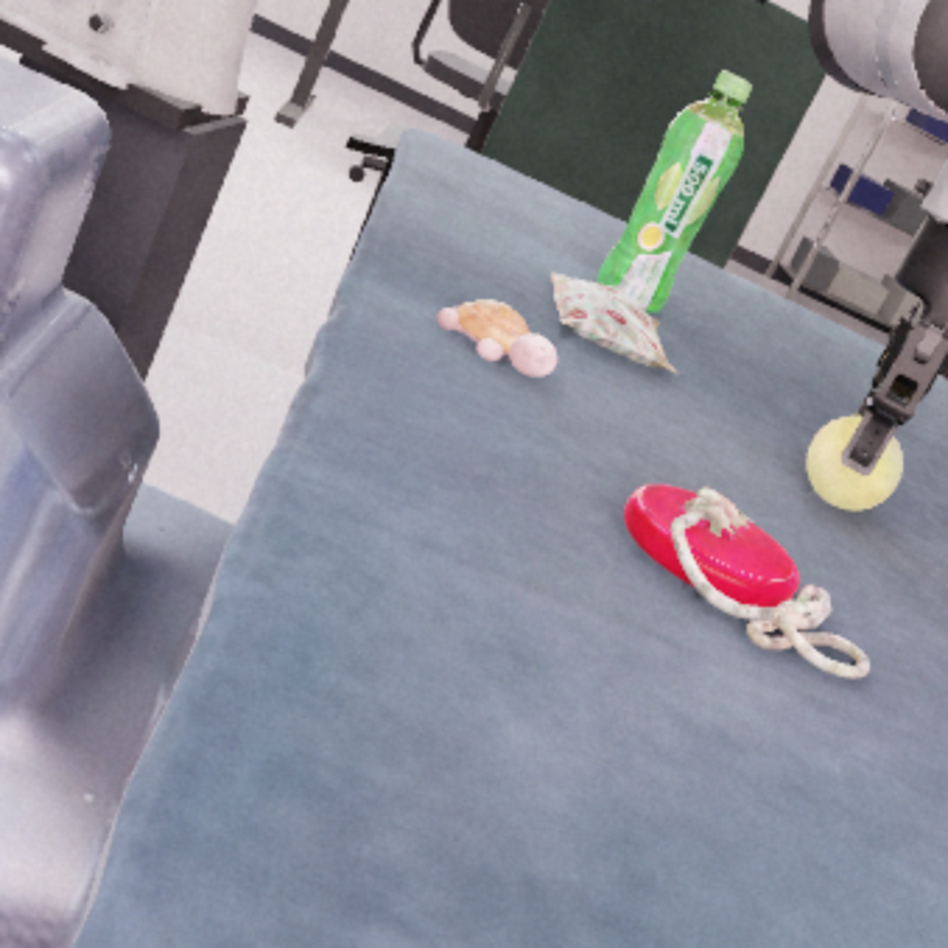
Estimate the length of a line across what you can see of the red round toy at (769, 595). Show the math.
Physical size ≈ 14.8 cm
Endpoints: (640, 488), (864, 673)
Size in pixels = √((864 - 640)² + (673 - 488)²) = 291 px
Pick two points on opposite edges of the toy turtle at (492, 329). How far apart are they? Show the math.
Physical size ≈ 7.2 cm
Endpoints: (461, 305), (548, 371)
Size in pixels = √((548 - 461)² + (371 - 305)²) = 109 px
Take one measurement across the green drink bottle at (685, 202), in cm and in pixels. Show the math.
Physical size ≈ 5.8 cm
Endpoints: (646, 183), (707, 213)
Size in pixels = √((707 - 646)² + (213 - 183)²) = 68 px
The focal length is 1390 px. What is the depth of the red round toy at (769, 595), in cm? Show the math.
Distance from the camera = focal length × physical size / size in pixels = 1390 × 14.8 / 291 = 70.7 cm
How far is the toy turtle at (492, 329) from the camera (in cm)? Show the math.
Distance from the camera = focal length × physical size / size in pixels = 1390 × 7.2 / 109 = 91.8 cm
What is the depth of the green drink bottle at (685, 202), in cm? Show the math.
Distance from the camera = focal length × physical size / size in pixels = 1390 × 5.8 / 68 = 118.6 cm
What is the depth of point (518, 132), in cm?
215.1
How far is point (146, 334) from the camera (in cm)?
119.0
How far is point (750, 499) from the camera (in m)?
0.867
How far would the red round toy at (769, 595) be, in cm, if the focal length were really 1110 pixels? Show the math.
Distance from the camera = focal length × physical size / size in pixels = 1110 × 14.8 / 291 = 56.5 cm
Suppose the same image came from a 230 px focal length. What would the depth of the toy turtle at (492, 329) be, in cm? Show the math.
Distance from the camera = focal length × physical size / size in pixels = 230 × 7.2 / 109 = 15.2 cm
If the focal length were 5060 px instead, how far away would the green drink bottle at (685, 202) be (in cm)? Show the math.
Distance from the camera = focal length × physical size / size in pixels = 5060 × 5.8 / 68 = 431.6 cm
